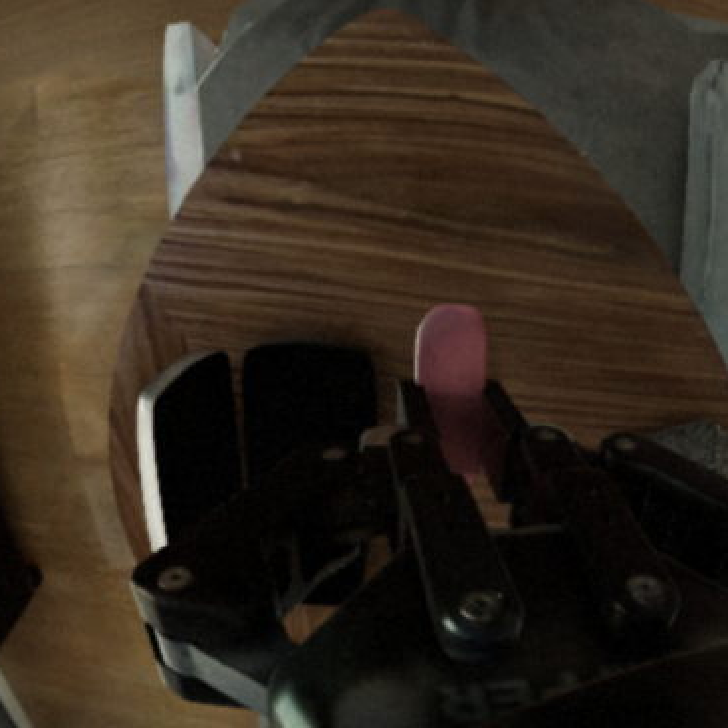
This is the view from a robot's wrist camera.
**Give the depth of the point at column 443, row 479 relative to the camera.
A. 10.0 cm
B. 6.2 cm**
A

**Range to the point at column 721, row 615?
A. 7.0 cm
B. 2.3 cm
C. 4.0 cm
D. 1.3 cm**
A

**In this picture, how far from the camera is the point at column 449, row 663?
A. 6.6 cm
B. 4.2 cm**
A

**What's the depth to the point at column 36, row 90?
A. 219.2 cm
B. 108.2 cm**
B

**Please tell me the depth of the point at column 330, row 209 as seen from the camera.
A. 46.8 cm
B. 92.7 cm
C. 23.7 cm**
C

